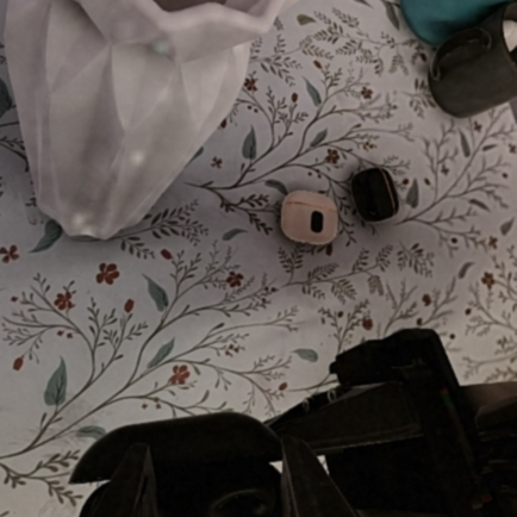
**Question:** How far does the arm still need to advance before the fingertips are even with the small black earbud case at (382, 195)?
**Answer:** About 11.6 in

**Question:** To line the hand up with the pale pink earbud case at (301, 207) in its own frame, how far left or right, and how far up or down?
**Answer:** 3.1 in right; 1.4 in down

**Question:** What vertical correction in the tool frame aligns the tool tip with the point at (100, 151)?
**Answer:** 2.2 in up

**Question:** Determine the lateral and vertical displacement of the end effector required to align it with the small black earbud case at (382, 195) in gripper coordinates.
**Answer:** 6.4 in right; 1.4 in down

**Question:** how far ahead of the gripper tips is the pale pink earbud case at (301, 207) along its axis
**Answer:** About 10.1 in

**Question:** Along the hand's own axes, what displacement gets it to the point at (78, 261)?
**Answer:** 3.9 in left; 2.1 in down; 7.7 in forward

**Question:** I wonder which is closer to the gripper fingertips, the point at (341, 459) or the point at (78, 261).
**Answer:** The point at (341, 459)

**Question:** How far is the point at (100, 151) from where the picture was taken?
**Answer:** About 5.3 in

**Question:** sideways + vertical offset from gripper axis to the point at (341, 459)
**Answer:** 2.3 in right; 3.1 in down

